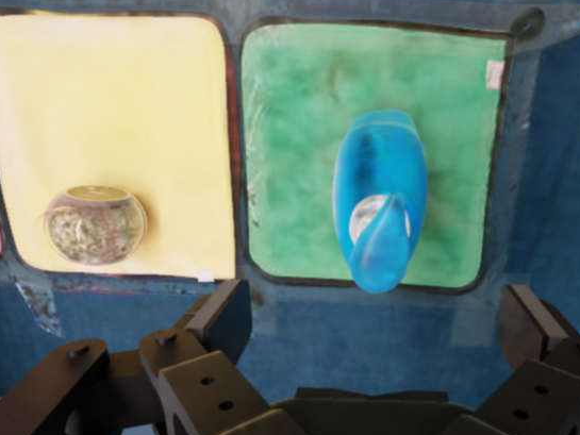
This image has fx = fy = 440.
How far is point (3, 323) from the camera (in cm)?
57.7
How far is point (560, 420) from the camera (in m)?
0.072
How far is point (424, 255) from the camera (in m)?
0.515
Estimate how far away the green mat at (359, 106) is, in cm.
47.3
